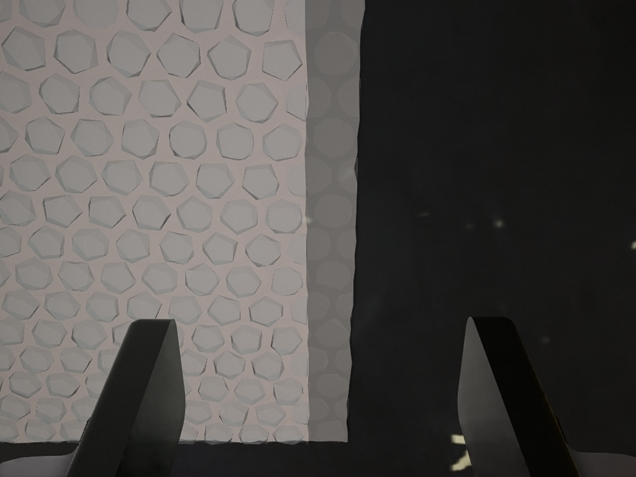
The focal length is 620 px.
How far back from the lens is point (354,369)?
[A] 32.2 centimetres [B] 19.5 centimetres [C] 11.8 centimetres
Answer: B
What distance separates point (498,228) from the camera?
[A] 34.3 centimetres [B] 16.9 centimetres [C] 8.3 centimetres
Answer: B
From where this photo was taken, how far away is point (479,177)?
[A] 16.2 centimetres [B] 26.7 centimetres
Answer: A
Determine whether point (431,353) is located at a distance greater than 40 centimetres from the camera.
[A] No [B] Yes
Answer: A
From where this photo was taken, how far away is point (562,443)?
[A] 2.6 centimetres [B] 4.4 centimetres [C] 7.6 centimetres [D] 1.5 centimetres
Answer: C
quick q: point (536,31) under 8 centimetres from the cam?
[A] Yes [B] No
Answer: B
